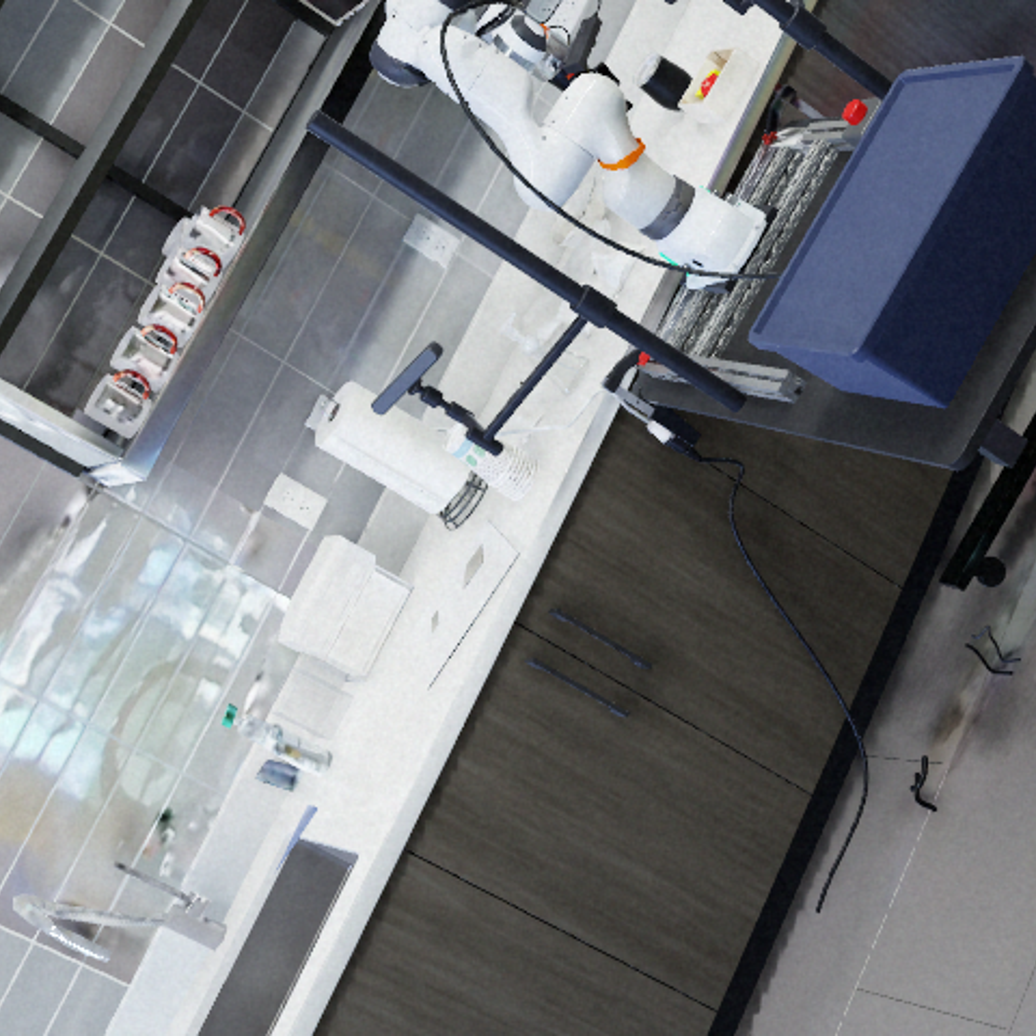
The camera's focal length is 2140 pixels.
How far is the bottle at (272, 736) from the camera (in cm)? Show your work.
Actual span ≈ 23.2 cm
Edge pixels: (224, 711), (330, 767)
Apparent span = √((330 − 224)² + (767 − 711)²) = 120 px
Distance from the camera = focal length × actual span ÷ apparent span = 2140 × 23.2 ÷ 120 = 413.7 cm
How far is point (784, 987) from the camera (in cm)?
407.8
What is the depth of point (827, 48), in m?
3.418
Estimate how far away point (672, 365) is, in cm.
346.8
